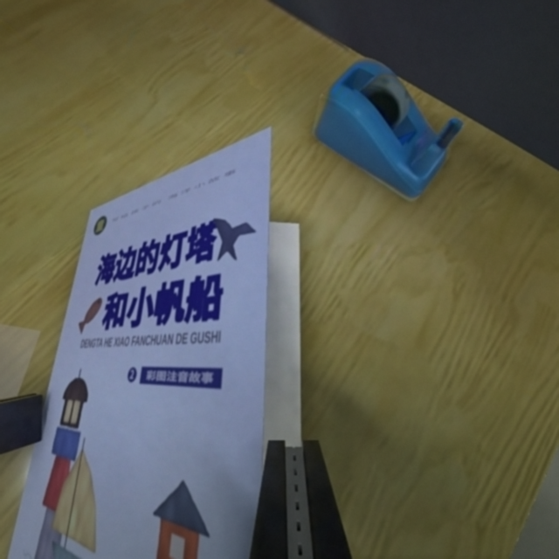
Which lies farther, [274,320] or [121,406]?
[274,320]

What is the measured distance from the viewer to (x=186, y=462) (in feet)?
0.325

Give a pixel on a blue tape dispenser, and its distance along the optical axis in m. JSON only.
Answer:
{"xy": [350, 119], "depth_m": 0.202}

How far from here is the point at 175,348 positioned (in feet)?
0.382

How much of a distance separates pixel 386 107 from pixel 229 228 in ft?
0.521

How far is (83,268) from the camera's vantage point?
6.91 inches

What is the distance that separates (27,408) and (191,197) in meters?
0.137

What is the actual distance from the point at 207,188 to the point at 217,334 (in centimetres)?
7.1

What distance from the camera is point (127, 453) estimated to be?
114 millimetres

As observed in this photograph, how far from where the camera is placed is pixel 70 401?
14.5 cm

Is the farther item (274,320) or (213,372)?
(274,320)

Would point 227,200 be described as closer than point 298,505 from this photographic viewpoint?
No

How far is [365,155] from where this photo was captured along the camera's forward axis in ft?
0.712

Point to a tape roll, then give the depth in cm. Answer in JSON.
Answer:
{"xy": [389, 93], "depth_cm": 19.1}

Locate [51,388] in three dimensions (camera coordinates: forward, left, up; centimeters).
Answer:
(15.7, 12.7, -6.1)

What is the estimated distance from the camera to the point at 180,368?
0.369 ft

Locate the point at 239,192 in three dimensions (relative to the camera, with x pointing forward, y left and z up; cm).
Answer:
(12.2, 1.7, 3.8)

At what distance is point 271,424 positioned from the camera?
166 millimetres

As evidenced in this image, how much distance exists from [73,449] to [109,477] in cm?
3.2
